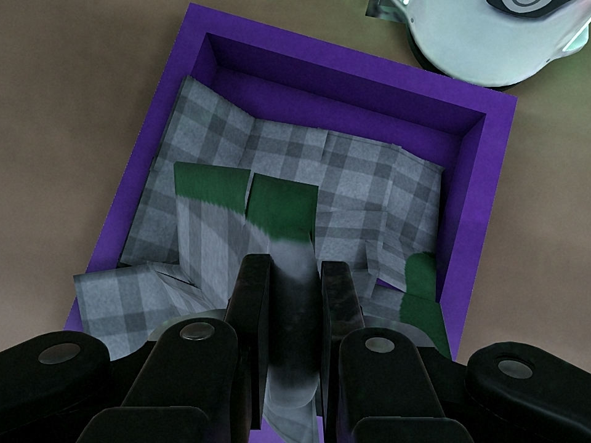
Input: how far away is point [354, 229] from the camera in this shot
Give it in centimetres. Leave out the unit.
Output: 36.4
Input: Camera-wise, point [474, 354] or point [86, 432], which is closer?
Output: point [86, 432]
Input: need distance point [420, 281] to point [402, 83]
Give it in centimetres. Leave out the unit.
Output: 16.3
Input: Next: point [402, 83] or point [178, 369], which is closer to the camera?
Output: point [178, 369]
